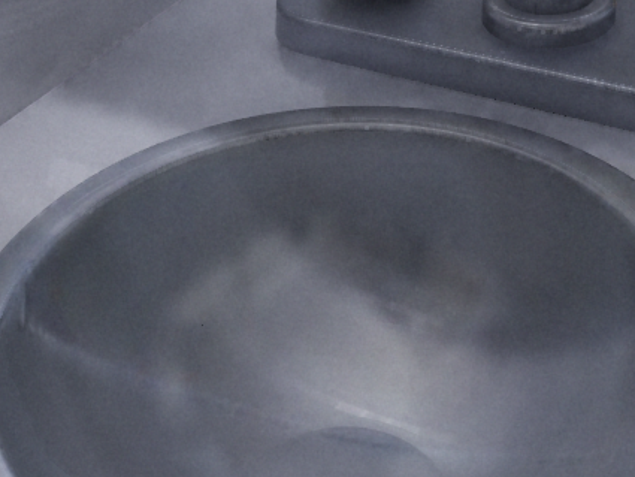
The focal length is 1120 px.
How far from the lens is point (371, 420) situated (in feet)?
0.934

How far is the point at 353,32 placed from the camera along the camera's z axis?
0.994ft

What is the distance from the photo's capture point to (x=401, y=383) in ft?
0.941

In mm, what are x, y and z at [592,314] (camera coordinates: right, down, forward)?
(62, 17, 256)

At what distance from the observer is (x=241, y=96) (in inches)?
11.84

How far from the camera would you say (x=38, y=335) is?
24.8 centimetres

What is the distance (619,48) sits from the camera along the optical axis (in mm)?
283

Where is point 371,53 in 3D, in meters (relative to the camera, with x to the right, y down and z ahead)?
(0.014, -0.050, 0.303)

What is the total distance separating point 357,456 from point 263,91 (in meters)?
0.100

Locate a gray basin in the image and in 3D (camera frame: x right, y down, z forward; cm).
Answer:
[414, 377], at (2.5, 3.6, 28.6)

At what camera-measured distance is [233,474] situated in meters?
0.274

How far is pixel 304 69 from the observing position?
1.015 feet
